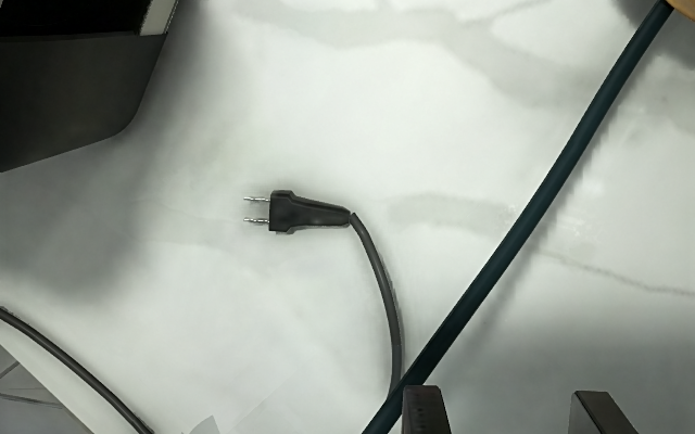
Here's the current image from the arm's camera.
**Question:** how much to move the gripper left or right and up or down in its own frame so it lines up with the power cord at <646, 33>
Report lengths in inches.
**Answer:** Right: 3.8 in, up: 3.4 in.

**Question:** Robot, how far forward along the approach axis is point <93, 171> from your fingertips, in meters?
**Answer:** Around 0.315 m.

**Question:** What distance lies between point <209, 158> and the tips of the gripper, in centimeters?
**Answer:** Around 32.6 cm.

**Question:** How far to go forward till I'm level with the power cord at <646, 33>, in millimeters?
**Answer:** Around 205 mm.

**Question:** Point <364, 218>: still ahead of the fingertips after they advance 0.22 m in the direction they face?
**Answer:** Yes.

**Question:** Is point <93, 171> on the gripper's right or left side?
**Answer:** Left.

